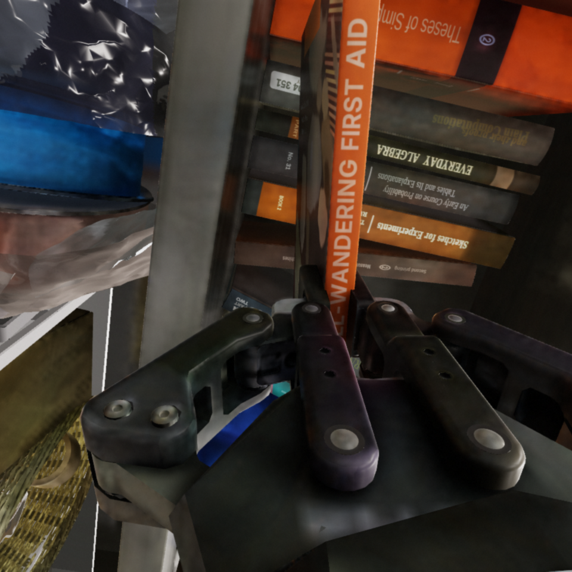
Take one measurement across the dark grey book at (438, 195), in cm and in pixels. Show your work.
Real size ~ 2.6 cm
Opposite edges: (435, 209), (442, 178)
Apparent size = sqrt((442 - 435)**2 + (209 - 178)**2) = 32 px
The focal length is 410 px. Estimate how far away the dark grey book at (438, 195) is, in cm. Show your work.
Depth = focal length * real size / apparent size = 410 * 2.6 / 32 = 33.3 cm
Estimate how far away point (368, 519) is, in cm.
6.4
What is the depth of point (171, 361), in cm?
9.9
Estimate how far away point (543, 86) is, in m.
0.28
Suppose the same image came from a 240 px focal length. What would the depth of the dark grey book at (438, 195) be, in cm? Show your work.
Depth = focal length * real size / apparent size = 240 * 2.6 / 32 = 19.5 cm
